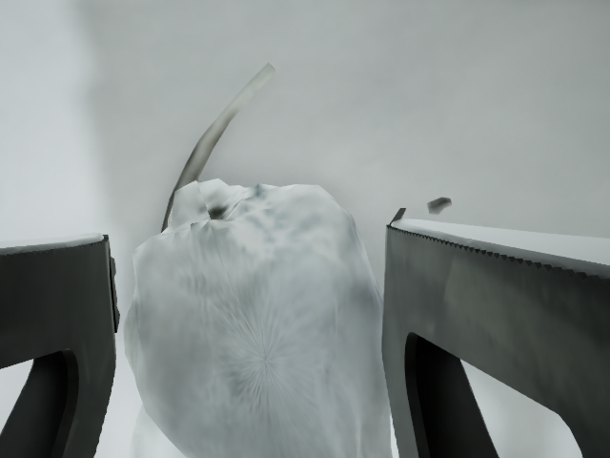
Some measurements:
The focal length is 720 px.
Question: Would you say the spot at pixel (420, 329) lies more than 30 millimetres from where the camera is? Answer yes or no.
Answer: Yes.

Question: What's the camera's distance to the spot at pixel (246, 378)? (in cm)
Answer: Approximately 8.8 centimetres.

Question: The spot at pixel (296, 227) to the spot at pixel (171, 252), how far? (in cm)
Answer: Approximately 1.6 centimetres.

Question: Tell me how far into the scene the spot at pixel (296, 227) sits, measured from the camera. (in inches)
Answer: Approximately 3.6 inches.

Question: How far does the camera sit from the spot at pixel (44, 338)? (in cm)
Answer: Approximately 6.3 centimetres.

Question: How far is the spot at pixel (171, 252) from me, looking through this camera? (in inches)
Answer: Approximately 3.6 inches.

